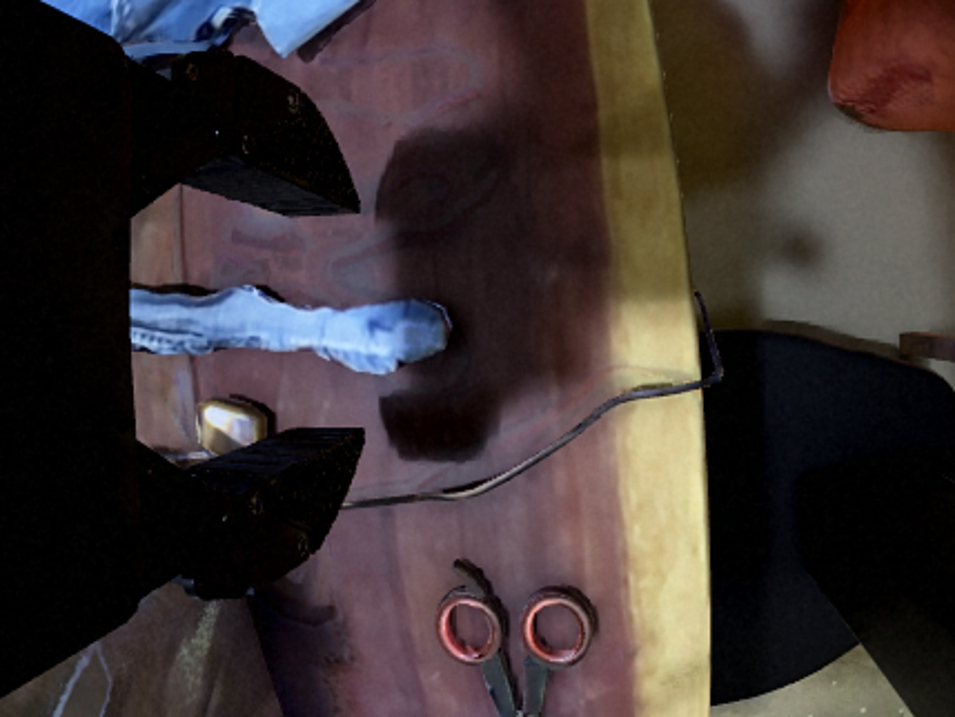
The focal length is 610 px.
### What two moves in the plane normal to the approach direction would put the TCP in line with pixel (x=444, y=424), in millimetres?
26 right, then 41 down

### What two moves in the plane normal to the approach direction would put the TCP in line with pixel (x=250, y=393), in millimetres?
62 left, then 31 down

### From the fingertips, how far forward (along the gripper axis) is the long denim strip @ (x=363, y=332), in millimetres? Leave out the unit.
41

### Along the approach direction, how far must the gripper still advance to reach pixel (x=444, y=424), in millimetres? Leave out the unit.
45

